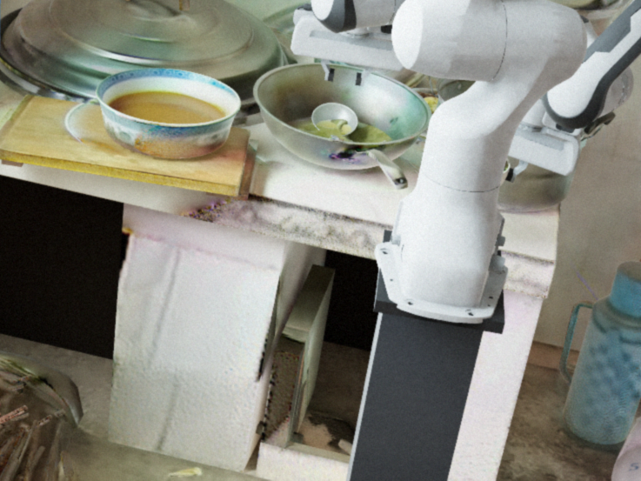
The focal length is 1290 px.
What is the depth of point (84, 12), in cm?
255.0
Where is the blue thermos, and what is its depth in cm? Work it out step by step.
Location: (588, 415)
Edge pixels: (581, 437), (635, 261)
Size in the image = √((635 − 581)² + (437 − 261)²) = 184 px
Real size ≈ 42.0 cm
Distance from the camera = focal length × real size ÷ size in the image = 1290 × 42.0 ÷ 184 = 294.5 cm
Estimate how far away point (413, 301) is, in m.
1.682
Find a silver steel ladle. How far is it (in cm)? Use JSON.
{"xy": [344, 112], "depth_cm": 247.4}
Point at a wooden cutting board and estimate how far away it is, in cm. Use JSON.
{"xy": [30, 135], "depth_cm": 219.7}
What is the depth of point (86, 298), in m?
2.804
